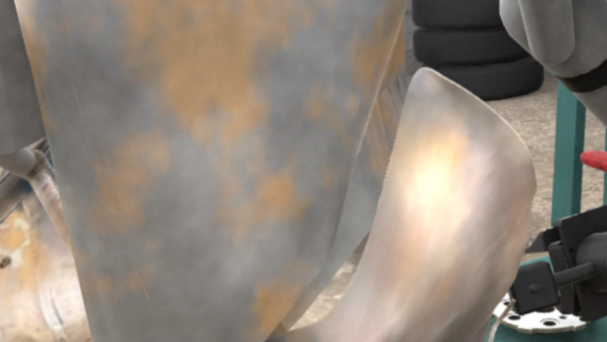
Q: How far does the camera sit from the red handled wire brush at pixel (594, 157)?
[a] 1.235 m [b] 5.823 m [c] 2.681 m [d] 12.645 m
A: a
Q: What's the range from the camera to pixel (172, 297)?
[a] 0.485 m [b] 1.036 m
A: a
Q: Depth-wise, pixel (566, 258) or pixel (460, 233): which comes first?
[a] pixel (460, 233) [b] pixel (566, 258)
A: a
